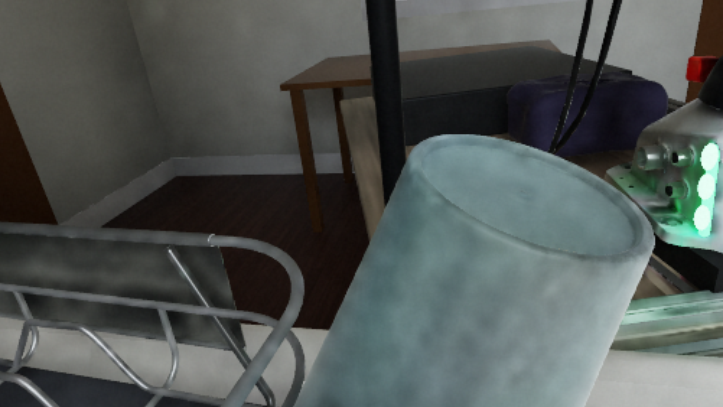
Of the point at (198, 243) and the point at (624, 111), the more remote from the camera is the point at (624, 111).
The point at (554, 399) sits 10.0 centimetres from the camera.
From where the picture was taken, the point at (629, 228) is about 10.5 centimetres away.
The distance between the lens and the point at (515, 94) is 78.3 centimetres.
Between the point at (673, 218) and the point at (433, 290), the lens is nearest to the point at (433, 290).
Going straight from the point at (624, 111) to the point at (433, 290) covers 73.2 centimetres.
